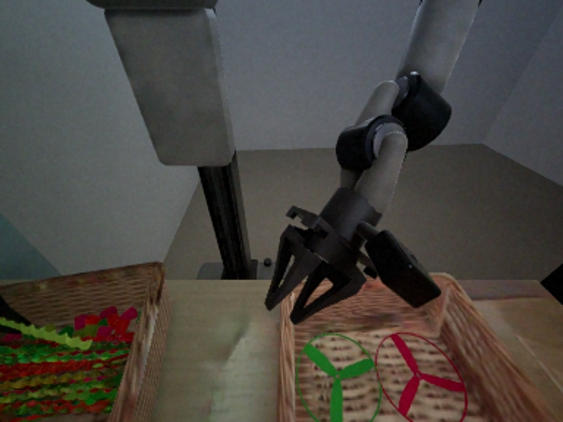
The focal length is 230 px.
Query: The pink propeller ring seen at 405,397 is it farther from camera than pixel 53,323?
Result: no
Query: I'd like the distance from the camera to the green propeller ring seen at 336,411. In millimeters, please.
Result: Estimated at 316 mm.
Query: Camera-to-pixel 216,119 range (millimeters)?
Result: I'd say 467 mm.
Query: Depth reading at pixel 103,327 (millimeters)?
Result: 396 mm from the camera.
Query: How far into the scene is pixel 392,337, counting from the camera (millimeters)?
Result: It's 392 mm away.
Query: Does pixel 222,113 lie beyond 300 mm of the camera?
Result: yes
